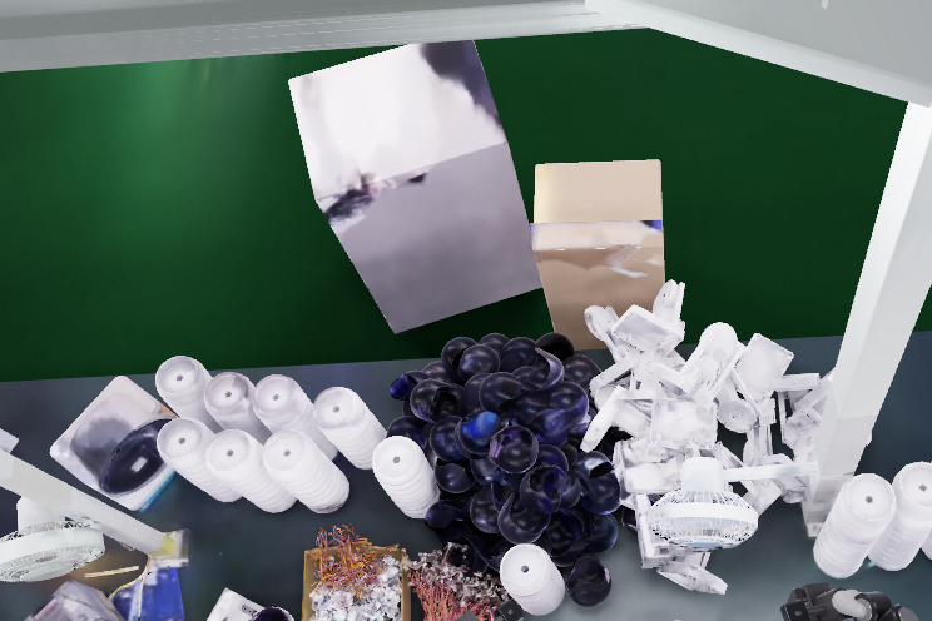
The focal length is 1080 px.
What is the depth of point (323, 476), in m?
2.352
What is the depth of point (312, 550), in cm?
237.2
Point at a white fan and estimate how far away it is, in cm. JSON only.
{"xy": [693, 516], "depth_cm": 198.7}
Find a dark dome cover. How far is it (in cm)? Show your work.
Pixel: (550, 506)
Opposite edges: (534, 513), (548, 465)
Apparent size = sqrt((548 - 534)^2 + (513 - 465)^2) = 50 px
Actual size: about 10.5 cm
Depth = focal length * actual size / apparent size = 1080 * 10.5 / 50 = 226.8 cm
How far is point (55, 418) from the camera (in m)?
2.674
